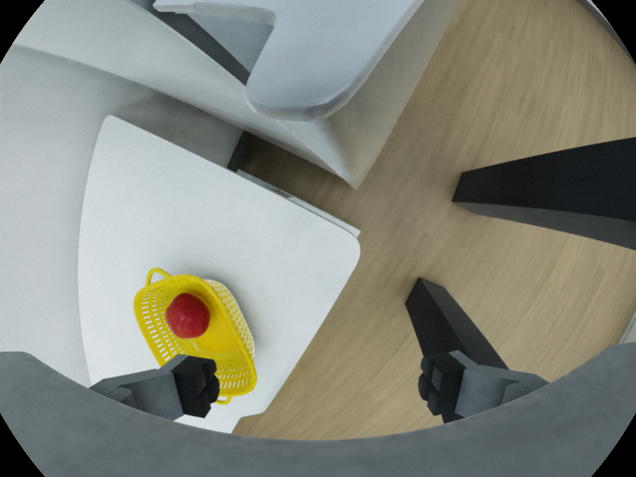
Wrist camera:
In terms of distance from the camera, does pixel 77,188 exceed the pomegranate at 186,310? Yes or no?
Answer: Yes.
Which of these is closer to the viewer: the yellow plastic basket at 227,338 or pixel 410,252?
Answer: yellow plastic basket at 227,338
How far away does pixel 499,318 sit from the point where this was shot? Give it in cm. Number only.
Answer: 99.4
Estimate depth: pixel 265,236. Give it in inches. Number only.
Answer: 13.2
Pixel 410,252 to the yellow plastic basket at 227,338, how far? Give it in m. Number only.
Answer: 0.863
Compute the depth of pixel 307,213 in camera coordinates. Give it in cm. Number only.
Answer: 32.1
